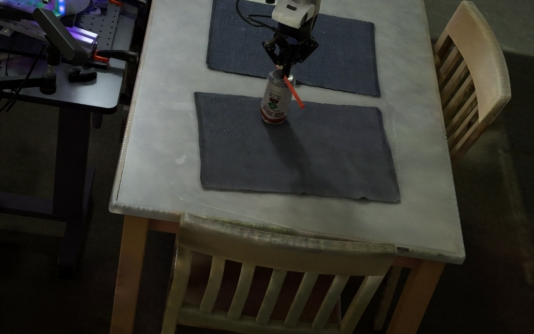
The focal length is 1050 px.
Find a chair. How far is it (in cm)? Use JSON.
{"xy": [220, 263], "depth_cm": 205.4}
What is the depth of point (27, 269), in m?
2.959
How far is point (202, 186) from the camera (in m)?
2.229
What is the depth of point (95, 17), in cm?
263.7
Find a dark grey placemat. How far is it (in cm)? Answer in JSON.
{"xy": [316, 148], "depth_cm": 239.0}
